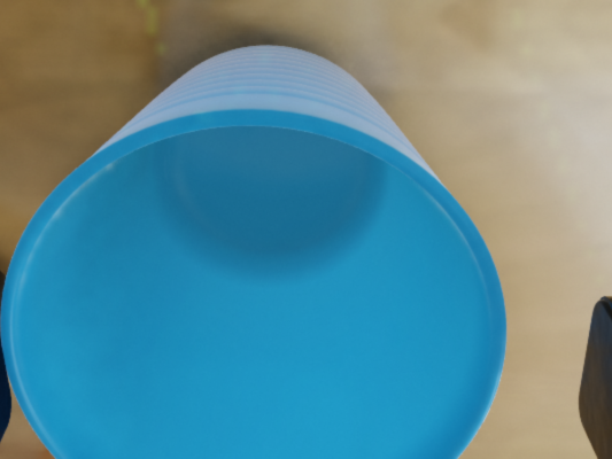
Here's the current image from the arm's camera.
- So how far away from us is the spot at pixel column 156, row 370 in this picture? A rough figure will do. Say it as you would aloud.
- Seventeen centimetres.
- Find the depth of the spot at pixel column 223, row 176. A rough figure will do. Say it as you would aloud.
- Twenty-one centimetres.
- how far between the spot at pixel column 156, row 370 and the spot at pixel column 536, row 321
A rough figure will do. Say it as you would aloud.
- Eleven centimetres.
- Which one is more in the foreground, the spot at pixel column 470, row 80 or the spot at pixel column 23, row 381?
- The spot at pixel column 23, row 381.
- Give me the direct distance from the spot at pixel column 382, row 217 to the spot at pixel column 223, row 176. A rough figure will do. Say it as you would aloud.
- Four centimetres.
